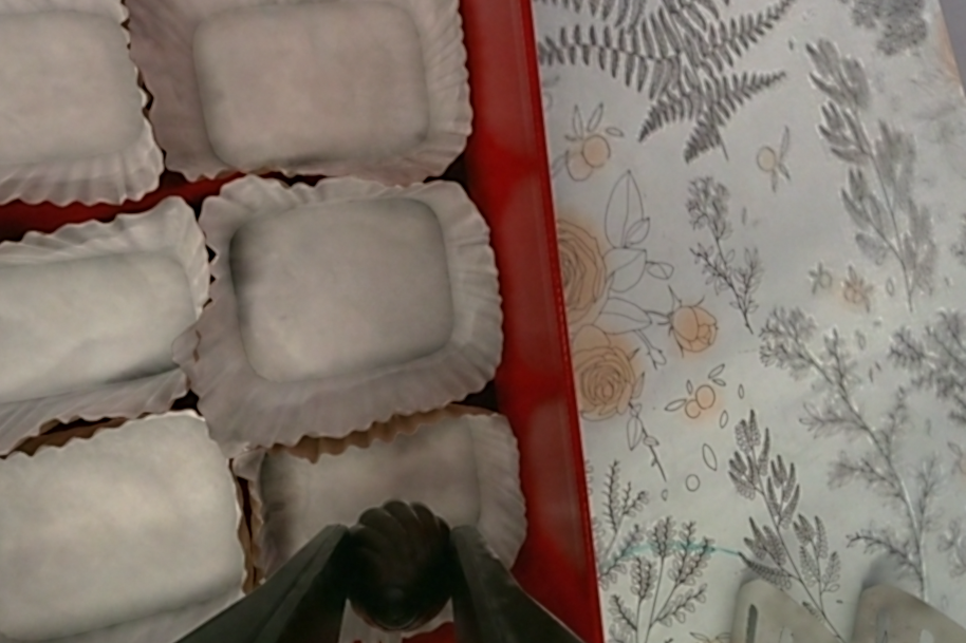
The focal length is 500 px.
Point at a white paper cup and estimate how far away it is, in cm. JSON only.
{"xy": [283, 2], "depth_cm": 14.4}
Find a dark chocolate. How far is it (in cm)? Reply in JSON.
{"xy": [397, 577], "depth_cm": 10.6}
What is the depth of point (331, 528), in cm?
11.4
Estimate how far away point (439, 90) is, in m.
0.15
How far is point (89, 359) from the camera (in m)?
0.14
